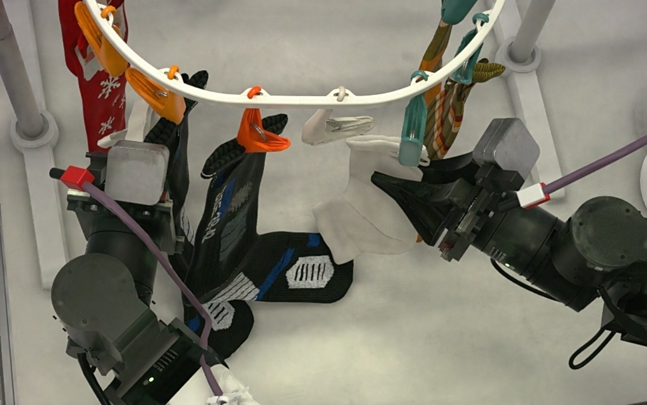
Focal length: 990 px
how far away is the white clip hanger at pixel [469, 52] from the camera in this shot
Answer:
28.3 inches
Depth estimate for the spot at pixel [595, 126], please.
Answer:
46.1 inches
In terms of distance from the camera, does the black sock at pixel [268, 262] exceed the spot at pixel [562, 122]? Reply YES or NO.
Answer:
NO
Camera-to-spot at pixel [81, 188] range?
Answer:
27.4 inches
